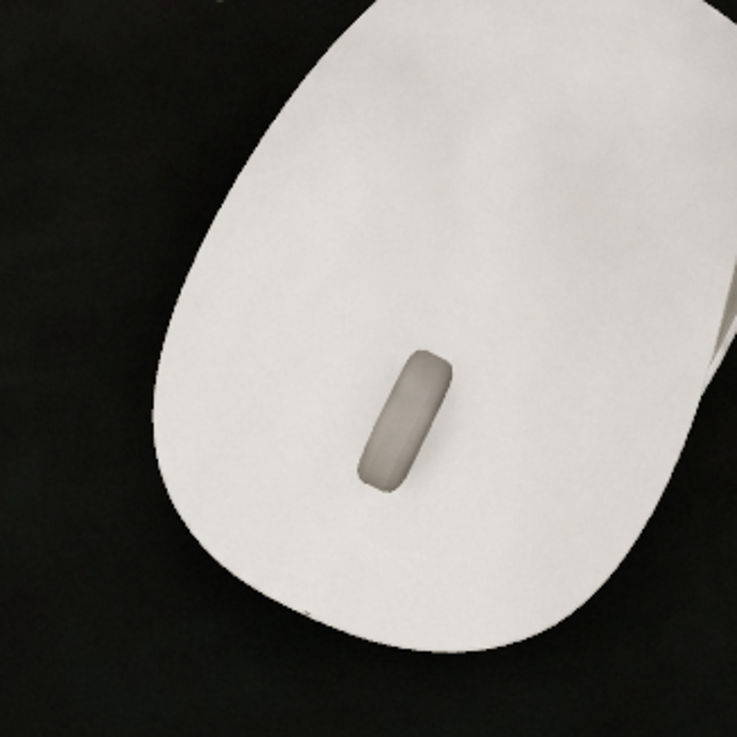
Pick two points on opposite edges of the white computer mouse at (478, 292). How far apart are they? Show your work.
True size ≈ 6.0 cm
Edges: (242, 174), (698, 402)
Size in pixels = √((698 - 242)² + (402 - 174)²) = 510 px
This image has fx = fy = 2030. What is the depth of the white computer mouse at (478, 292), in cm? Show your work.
Depth = focal length × true size / size in pixels = 2030 × 6.0 / 510 = 23.9 cm
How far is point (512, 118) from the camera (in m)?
0.234
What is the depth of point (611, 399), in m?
0.230
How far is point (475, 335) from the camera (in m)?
0.226
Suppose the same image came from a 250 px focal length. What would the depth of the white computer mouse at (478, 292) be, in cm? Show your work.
Depth = focal length × true size / size in pixels = 250 × 6.0 / 510 = 2.9 cm
